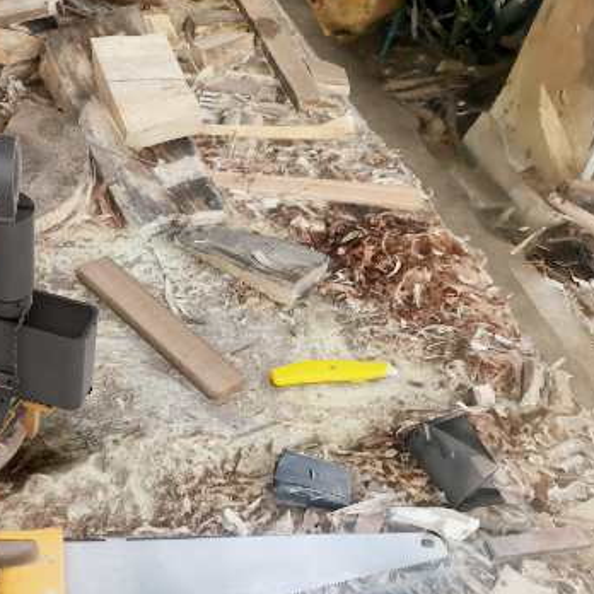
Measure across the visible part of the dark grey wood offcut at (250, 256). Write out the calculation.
True size ~ 17.7 cm
Edges: (186, 231), (315, 282)
Size in the image = sqrt((315 - 186)**2 + (282 - 231)**2) = 139 px
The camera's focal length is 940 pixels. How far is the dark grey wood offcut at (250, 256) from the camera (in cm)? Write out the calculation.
Depth = focal length * true size / size in the image = 940 * 17.7 / 139 = 119.7 cm
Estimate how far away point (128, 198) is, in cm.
119.1
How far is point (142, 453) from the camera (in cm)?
93.0
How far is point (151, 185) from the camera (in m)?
1.201
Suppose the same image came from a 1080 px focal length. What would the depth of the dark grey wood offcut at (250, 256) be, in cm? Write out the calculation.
Depth = focal length * true size / size in the image = 1080 * 17.7 / 139 = 137.5 cm
